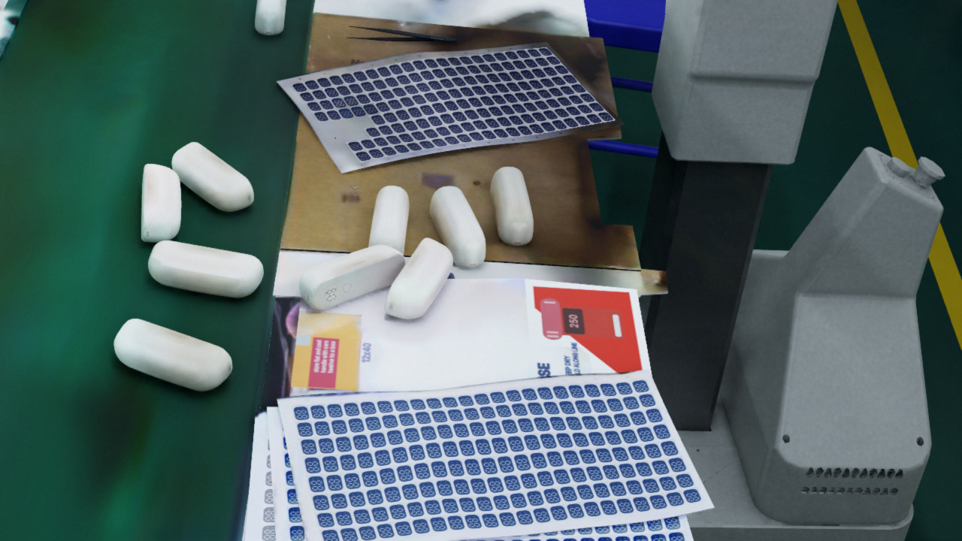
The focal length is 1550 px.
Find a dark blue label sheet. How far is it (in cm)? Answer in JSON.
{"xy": [531, 105], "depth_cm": 182.6}
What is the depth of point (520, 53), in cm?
192.3
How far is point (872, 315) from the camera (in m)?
2.089
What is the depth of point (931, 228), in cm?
203.6
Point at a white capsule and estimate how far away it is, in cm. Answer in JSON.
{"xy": [373, 264], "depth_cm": 148.4}
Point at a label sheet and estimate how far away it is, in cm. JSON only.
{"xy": [285, 518], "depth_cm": 124.5}
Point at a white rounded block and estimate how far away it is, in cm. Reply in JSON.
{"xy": [417, 274], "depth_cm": 147.5}
